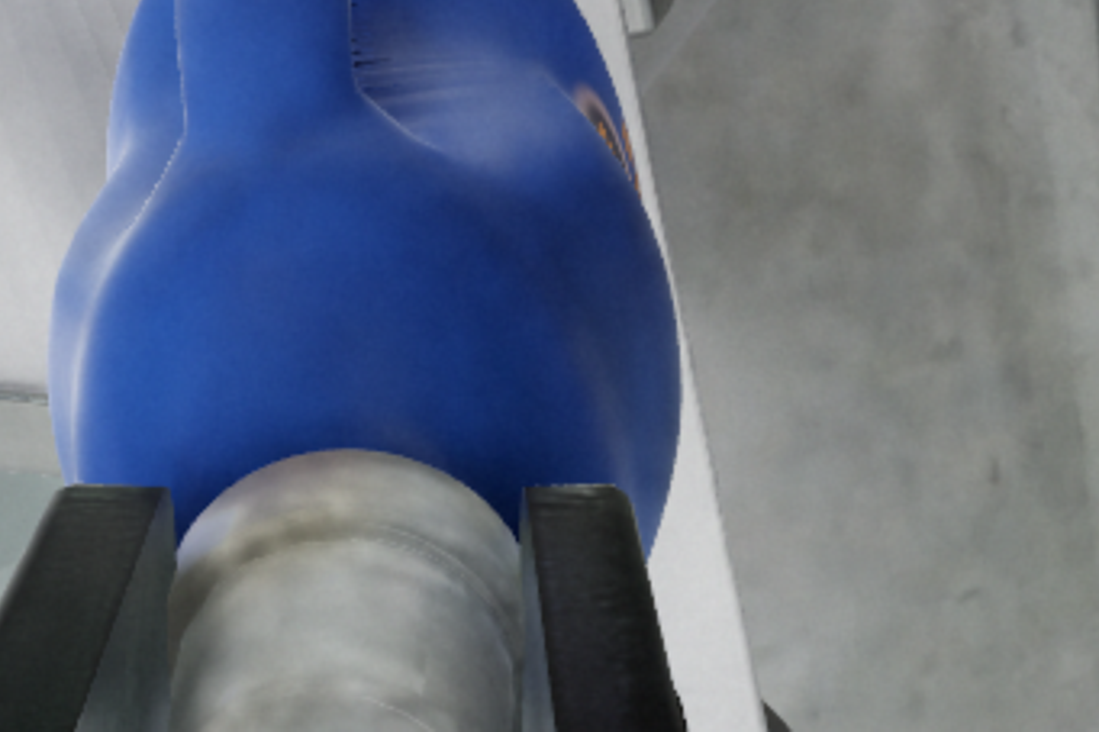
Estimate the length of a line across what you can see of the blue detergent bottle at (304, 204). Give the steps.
True span ≈ 4.6 cm
Edge pixels: (96, 199), (647, 214)
Apparent span = √((647 - 96)² + (214 - 199)²) = 551 px
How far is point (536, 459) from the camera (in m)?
0.123
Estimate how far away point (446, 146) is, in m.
0.139
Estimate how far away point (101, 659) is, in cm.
9.4
